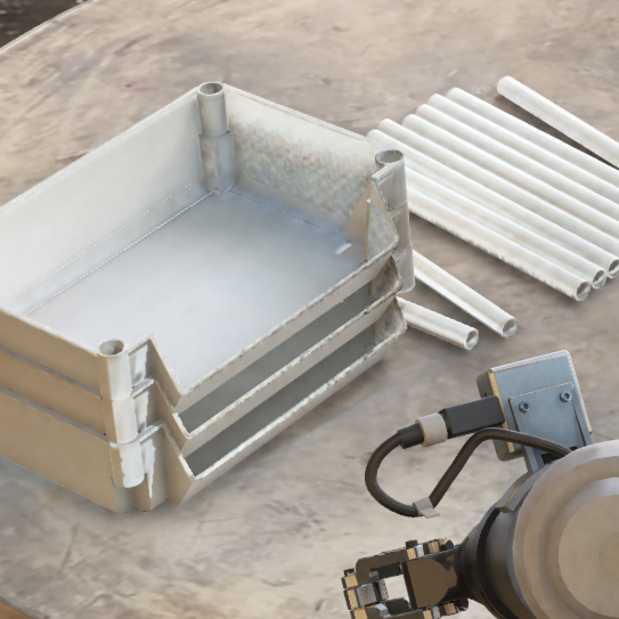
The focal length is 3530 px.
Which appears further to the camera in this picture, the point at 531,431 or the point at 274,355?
the point at 274,355

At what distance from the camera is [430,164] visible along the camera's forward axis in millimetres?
2416

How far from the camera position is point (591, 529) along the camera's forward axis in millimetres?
1480

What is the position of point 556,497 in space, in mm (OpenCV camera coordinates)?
(105, 80, 1500)

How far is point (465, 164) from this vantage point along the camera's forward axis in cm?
241.2

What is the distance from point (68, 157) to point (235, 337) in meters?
0.362

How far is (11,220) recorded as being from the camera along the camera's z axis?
2.192 metres

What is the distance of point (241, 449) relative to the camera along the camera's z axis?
2130 mm

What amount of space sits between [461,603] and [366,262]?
505 mm

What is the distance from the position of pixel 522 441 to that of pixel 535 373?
0.035 metres

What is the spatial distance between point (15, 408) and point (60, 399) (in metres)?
0.048

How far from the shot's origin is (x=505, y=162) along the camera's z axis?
2.420m

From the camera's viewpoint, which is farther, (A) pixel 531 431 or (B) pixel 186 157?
(B) pixel 186 157

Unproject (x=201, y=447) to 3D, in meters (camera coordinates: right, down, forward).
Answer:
(-0.067, 0.085, 2.183)

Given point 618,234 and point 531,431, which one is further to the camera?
point 618,234

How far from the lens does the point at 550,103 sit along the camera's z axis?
2.471 meters

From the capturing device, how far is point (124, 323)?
2193 millimetres

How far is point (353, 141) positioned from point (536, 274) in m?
0.165

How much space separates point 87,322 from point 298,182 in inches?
6.99

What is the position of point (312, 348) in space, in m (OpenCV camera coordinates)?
(0.002, 0.024, 2.156)

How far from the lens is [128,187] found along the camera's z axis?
89.11 inches
